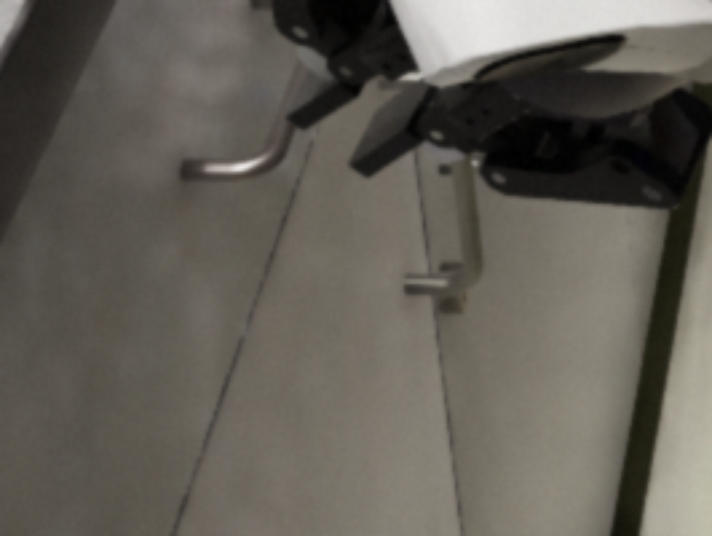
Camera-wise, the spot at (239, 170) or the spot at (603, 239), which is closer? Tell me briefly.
That would be the spot at (239, 170).

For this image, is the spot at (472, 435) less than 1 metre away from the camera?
No

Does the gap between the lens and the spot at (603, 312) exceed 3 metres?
No

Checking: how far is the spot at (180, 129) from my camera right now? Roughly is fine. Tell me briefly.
Maybe 1.0 metres.

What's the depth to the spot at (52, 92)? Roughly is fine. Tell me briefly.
Maybe 0.8 metres.

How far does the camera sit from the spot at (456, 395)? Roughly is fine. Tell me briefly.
I'd say 1.4 metres.

